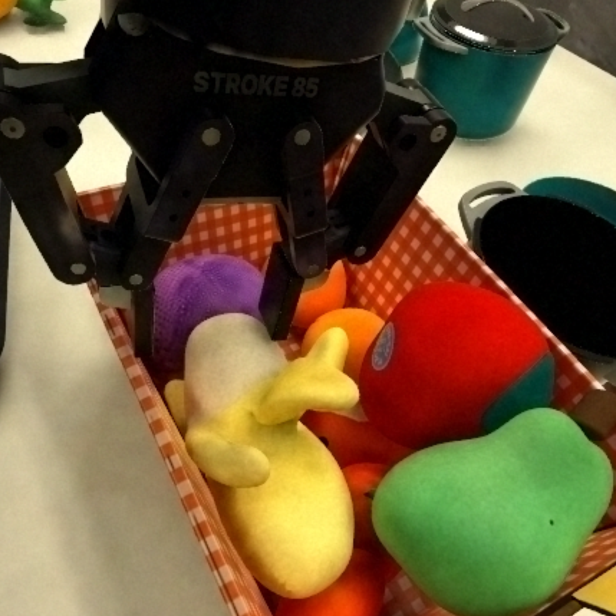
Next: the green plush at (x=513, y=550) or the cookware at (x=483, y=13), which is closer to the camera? Closer: the green plush
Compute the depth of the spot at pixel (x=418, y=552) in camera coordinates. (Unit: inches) Approximately 7.0 inches.
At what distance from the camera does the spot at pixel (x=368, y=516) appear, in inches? Roughly 8.8 inches from the viewpoint.
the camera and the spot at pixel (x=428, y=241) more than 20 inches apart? No
